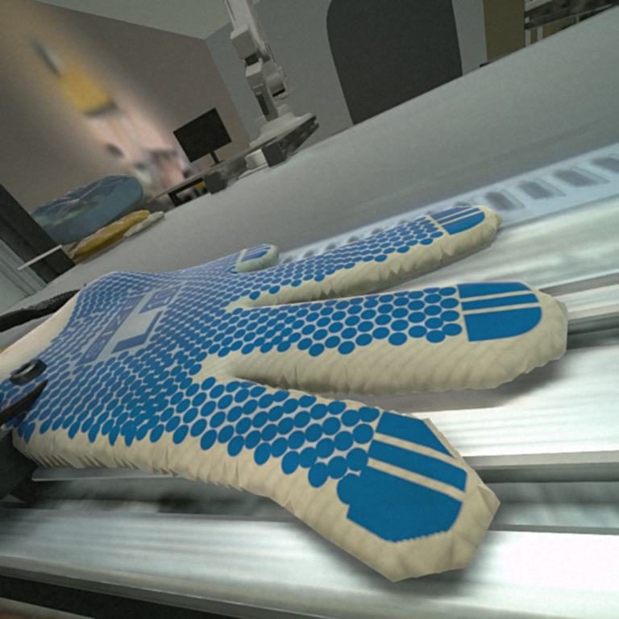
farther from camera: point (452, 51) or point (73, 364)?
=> Point (452, 51).
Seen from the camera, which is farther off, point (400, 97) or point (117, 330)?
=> Point (400, 97).
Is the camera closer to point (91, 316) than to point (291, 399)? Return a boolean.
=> False
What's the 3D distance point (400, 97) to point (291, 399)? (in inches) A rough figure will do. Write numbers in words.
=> Sixty inches.
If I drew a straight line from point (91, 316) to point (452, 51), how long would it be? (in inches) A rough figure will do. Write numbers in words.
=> Sixty-two inches.
